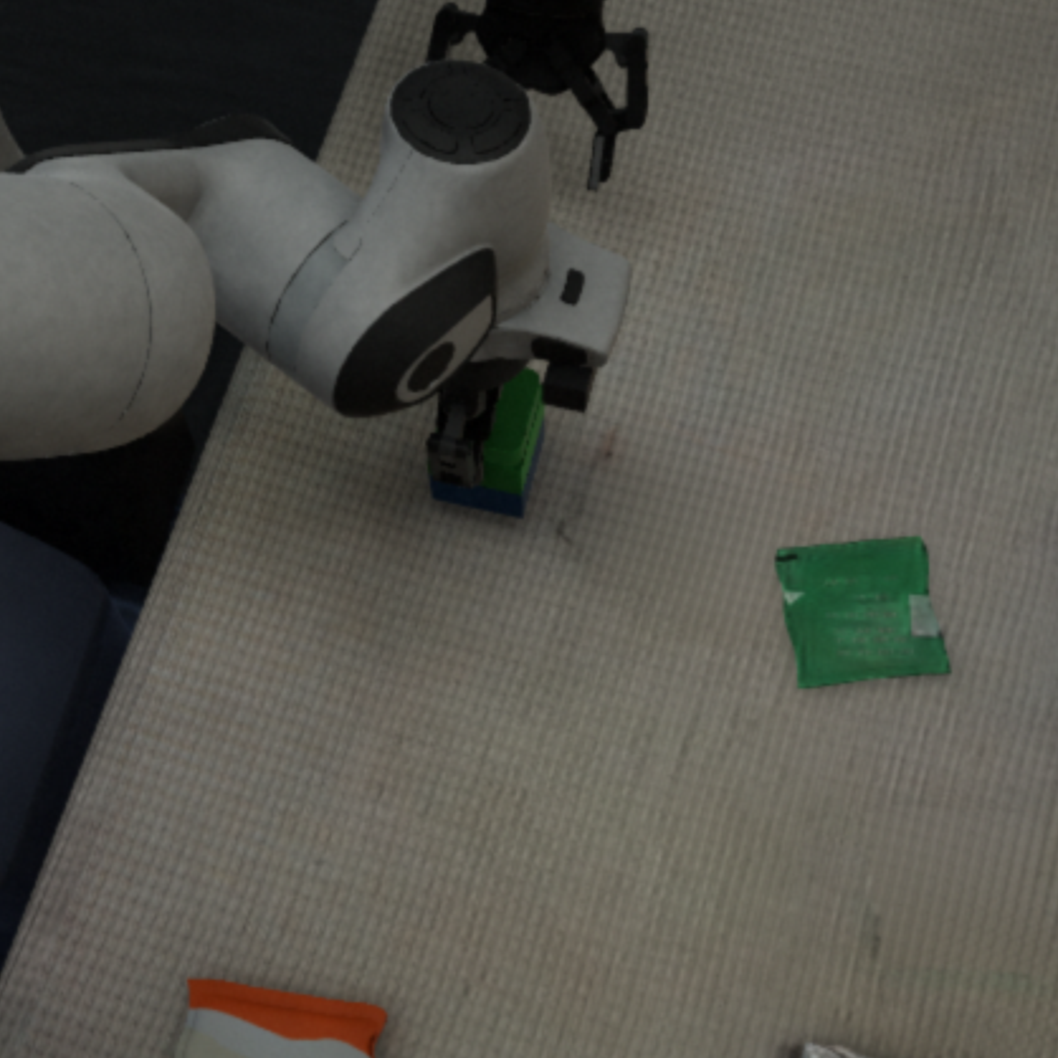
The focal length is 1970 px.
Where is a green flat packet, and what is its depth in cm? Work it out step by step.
Pixel: (871, 611)
Edges: (784, 619), (931, 602)
Size in the image = sqrt((931 - 784)**2 + (619 - 602)**2) = 148 px
Physical size ~ 9.6 cm
Distance = focal length * physical size / size in the image = 1970 * 9.6 / 148 = 127.8 cm
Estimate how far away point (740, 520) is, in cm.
131.7
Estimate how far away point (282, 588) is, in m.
1.315
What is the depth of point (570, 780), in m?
1.258
